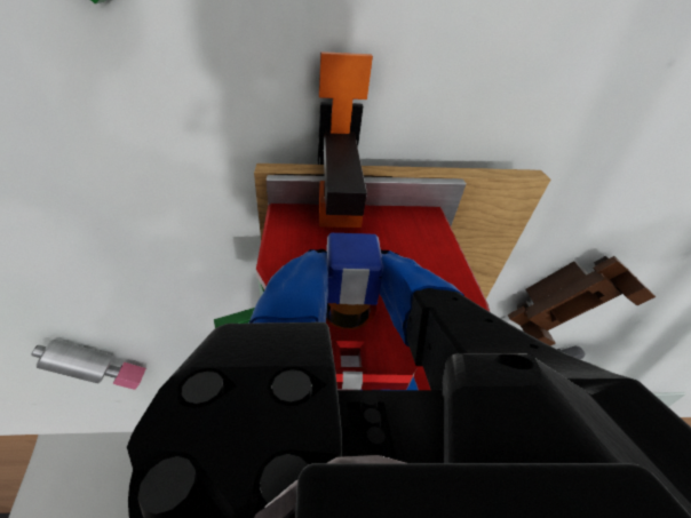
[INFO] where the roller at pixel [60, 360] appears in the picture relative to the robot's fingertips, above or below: below
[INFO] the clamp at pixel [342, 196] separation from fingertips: 30 millimetres
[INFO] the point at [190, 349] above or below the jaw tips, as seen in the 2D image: below
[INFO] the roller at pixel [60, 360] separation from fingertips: 318 millimetres
